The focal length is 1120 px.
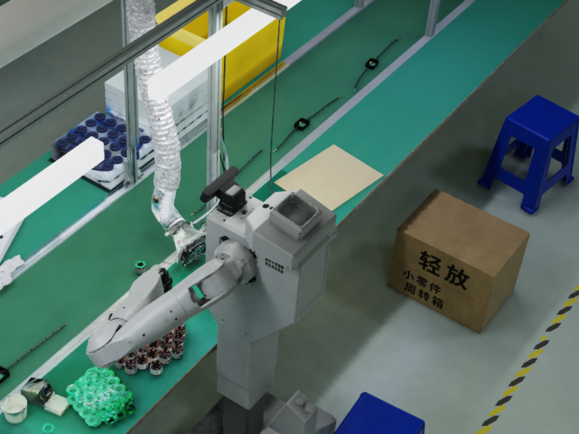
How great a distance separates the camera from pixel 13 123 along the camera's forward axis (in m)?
3.303

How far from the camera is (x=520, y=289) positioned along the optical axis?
5.595 meters

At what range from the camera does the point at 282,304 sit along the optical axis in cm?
373.7

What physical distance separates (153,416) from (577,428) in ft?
6.181

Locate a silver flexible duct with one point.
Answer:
(167, 181)

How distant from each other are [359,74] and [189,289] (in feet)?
7.476

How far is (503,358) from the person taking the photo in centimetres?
524.8

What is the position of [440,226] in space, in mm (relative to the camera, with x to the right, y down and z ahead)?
(722, 47, 5321)

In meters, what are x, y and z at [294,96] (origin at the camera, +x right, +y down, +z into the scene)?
(0.023, -0.585, 5.412)

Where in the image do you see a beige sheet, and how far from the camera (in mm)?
[339,175], 4959 mm

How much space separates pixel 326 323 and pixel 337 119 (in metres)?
0.973

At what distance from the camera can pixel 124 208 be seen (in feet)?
15.532

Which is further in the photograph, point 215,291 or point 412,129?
point 412,129

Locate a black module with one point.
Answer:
(0,378)

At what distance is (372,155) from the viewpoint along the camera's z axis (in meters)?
5.090

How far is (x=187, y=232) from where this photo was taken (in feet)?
14.468

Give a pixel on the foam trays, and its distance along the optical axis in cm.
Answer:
[101, 176], 477.8 cm

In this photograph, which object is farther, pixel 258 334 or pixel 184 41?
pixel 184 41

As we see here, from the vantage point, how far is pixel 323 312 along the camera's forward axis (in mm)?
5389

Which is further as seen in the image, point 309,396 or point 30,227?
point 309,396

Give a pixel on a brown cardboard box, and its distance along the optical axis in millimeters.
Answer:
(447, 245), 5225 millimeters

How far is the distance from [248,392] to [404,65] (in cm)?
218.6
